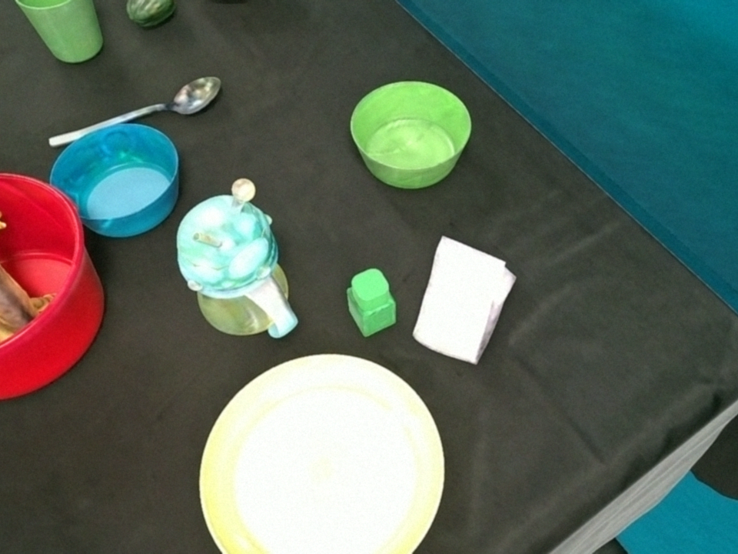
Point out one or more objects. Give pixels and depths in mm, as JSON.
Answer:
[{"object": "yellow plate", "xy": [289, 484], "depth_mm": 549}, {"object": "small green block", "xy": [377, 305], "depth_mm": 586}, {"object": "blue bowl", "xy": [127, 176], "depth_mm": 722}, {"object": "green bowl", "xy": [424, 126], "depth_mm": 743}, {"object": "white folded cloth", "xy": [479, 293], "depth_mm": 624}]

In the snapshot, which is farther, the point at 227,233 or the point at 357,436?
the point at 357,436

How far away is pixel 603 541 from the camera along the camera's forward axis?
794 mm

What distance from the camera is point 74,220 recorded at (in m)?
0.574

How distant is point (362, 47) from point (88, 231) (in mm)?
361

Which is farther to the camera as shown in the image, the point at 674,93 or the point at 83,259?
the point at 83,259

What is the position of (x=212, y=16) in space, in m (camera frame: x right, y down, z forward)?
(-0.185, -0.308, 0.854)

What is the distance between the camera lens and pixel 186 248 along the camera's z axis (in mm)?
534

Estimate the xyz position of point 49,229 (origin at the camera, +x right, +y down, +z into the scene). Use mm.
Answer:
(-283, -42, 645)

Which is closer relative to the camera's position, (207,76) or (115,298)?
(115,298)

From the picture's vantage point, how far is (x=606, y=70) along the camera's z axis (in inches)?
23.61

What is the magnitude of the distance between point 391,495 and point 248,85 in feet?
1.554

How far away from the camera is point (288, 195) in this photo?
0.705 meters

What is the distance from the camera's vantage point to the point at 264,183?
2.341 ft

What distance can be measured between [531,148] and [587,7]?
183 mm

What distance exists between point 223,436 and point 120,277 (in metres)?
0.195

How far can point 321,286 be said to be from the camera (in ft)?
2.121

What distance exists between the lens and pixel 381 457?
557 mm
